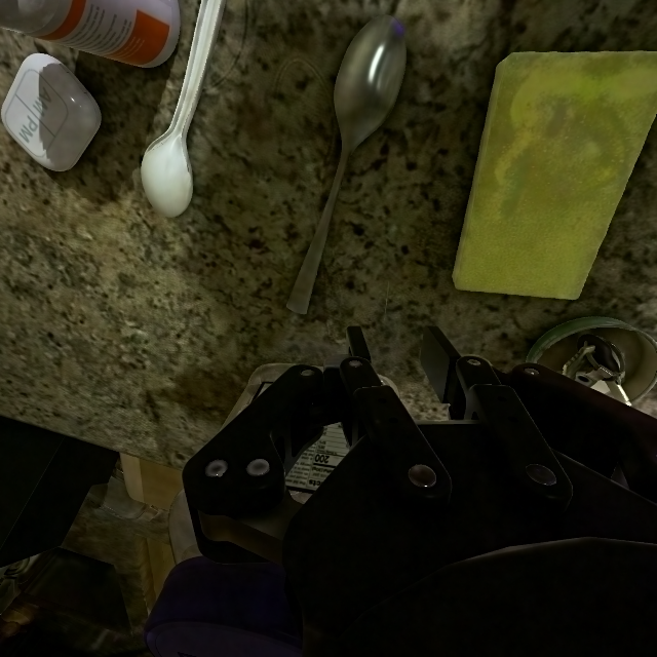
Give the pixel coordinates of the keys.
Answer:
(594,354)

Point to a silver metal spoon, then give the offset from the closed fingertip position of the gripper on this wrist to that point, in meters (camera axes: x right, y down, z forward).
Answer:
[375, 73], offset (-0.008, -0.134, -0.007)

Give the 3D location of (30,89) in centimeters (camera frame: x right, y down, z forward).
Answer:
(-17.1, -13.7, 19.1)

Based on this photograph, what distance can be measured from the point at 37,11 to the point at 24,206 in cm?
18.6

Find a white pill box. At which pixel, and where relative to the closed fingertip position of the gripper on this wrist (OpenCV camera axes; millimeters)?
[68,119], offset (-184, -131, 24)

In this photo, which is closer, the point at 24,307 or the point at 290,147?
the point at 290,147

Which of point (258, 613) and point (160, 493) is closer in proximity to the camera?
point (258, 613)

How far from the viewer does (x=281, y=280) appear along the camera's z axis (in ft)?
0.80

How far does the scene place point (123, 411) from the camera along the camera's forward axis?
352 millimetres

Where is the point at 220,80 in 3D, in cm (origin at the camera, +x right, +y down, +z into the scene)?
(-6.2, -14.2, 19.1)

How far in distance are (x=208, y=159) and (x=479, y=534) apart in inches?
9.22

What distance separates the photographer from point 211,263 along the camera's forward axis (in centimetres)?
24.8

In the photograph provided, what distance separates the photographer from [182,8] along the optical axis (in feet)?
0.58

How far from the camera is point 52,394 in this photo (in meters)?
0.36

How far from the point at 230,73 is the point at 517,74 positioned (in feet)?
0.49

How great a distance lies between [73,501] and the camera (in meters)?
0.49

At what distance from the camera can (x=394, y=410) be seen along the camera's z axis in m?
0.09

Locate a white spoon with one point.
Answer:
[169, 172]

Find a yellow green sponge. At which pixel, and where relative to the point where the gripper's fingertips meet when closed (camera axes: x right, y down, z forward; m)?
(552,166), offset (0.079, -0.088, -0.007)

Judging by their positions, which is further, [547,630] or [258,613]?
[258,613]

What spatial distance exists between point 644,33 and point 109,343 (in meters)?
0.41

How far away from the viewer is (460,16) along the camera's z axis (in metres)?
0.16
